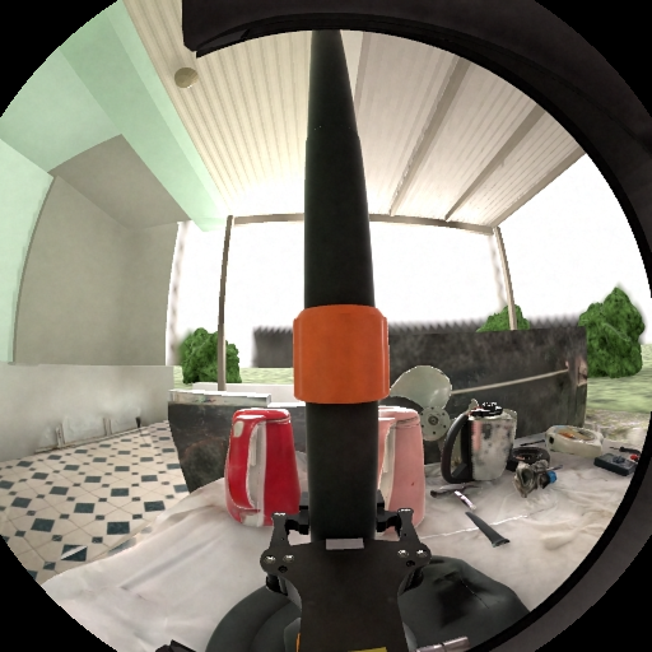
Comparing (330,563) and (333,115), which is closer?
(330,563)

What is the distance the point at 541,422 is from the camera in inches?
34.33

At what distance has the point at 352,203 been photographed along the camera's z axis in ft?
0.49

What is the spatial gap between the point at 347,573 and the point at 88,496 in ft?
6.29

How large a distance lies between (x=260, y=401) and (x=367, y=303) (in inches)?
40.03

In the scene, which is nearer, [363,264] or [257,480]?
[363,264]

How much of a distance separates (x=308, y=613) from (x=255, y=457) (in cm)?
42.5

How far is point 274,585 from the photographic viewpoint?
0.10 meters

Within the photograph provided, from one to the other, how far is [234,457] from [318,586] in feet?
1.24

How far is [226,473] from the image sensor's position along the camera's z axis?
1.553ft

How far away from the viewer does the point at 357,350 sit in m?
0.13

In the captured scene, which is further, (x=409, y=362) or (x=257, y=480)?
(x=409, y=362)

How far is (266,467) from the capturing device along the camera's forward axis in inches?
17.83

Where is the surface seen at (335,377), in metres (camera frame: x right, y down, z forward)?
(0.005, 0.025, 0.129)

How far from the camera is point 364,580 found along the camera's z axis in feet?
0.28

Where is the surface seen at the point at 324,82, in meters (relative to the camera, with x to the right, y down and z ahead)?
(-0.002, -0.219, 0.168)

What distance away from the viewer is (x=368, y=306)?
5.55 inches
